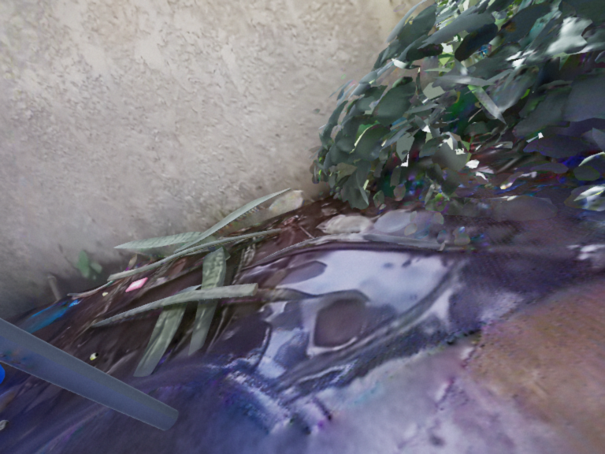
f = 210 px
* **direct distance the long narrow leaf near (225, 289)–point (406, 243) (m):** 0.350
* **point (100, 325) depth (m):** 0.551
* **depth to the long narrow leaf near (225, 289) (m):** 0.409
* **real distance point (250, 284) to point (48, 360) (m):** 0.251
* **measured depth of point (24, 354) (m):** 0.173
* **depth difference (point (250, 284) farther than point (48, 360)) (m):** 0.220
